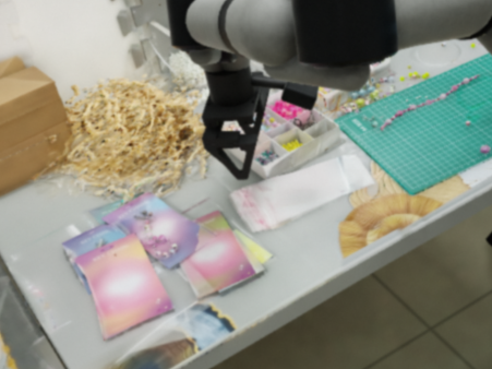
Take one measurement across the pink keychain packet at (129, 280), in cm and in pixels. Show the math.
True span ≈ 8.1 cm
Endpoints: (94, 297), (153, 269)
Apparent span = √((153 − 94)² + (297 − 269)²) = 65 px
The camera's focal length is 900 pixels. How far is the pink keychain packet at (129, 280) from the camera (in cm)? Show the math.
Distance = focal length × true span ÷ apparent span = 900 × 8.1 ÷ 65 = 112.2 cm
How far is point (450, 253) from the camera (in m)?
2.16
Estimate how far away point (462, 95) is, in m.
1.36
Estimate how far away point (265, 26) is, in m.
0.77
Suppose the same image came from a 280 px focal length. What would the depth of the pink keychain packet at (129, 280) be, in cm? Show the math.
Distance = focal length × true span ÷ apparent span = 280 × 8.1 ÷ 65 = 34.9 cm
